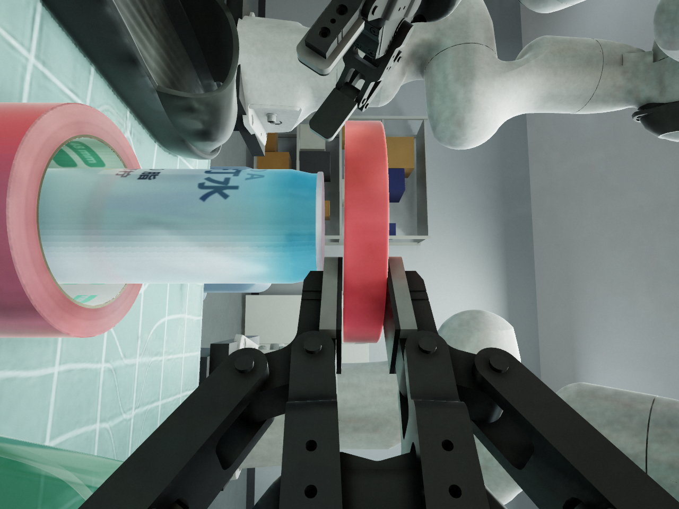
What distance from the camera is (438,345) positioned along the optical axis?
0.112 metres

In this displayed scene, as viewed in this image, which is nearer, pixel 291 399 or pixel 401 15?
pixel 291 399

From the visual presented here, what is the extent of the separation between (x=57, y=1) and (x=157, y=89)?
0.236ft

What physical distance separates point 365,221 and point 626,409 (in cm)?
41.9

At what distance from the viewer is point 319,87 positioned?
1.925ft

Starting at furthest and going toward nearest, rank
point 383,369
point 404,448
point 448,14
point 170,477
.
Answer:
point 383,369 → point 448,14 → point 404,448 → point 170,477

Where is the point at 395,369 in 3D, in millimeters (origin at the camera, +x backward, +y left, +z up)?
(-127, -18, -37)

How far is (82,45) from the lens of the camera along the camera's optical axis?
23.4 centimetres

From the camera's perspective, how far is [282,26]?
0.579 meters

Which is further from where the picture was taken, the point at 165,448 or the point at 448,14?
the point at 448,14

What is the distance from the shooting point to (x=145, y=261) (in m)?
0.161

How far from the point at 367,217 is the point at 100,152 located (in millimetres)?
142

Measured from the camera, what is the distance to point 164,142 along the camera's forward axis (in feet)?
1.105

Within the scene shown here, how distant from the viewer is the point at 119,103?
28.2 cm

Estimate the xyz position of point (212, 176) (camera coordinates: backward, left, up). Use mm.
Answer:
(-165, 52, 32)

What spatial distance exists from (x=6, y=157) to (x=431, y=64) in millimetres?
588

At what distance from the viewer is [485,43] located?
577 mm

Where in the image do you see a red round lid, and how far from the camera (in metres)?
(366,186), 0.134 metres
